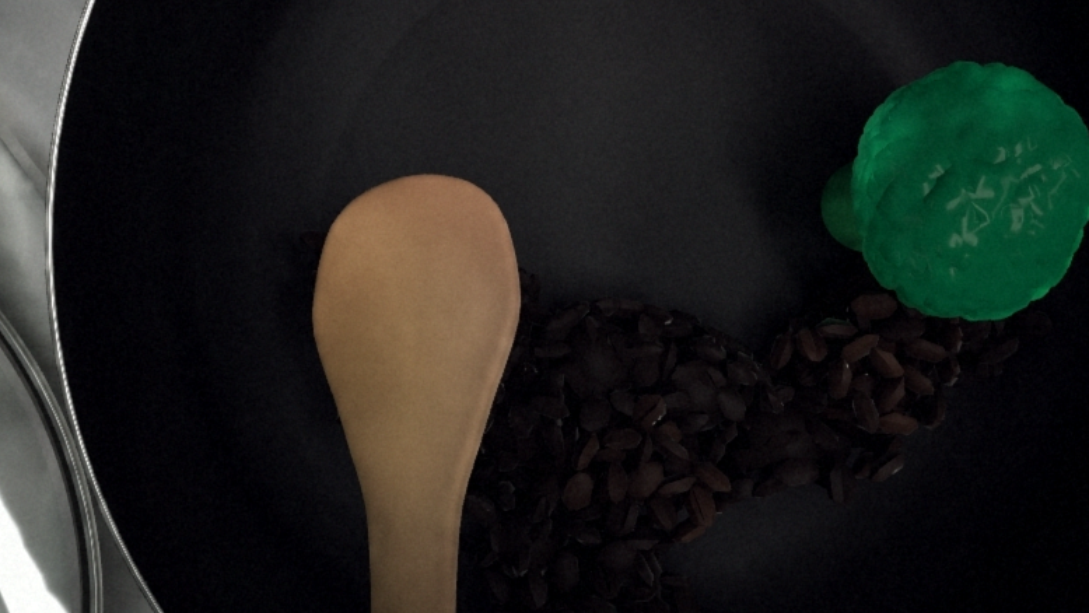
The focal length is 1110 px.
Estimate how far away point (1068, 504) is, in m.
0.264
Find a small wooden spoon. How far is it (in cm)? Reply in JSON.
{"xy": [426, 395], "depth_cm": 13.7}
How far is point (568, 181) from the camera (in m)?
0.297
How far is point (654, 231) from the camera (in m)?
0.297
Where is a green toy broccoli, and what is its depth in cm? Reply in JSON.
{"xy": [962, 174], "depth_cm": 22.5}
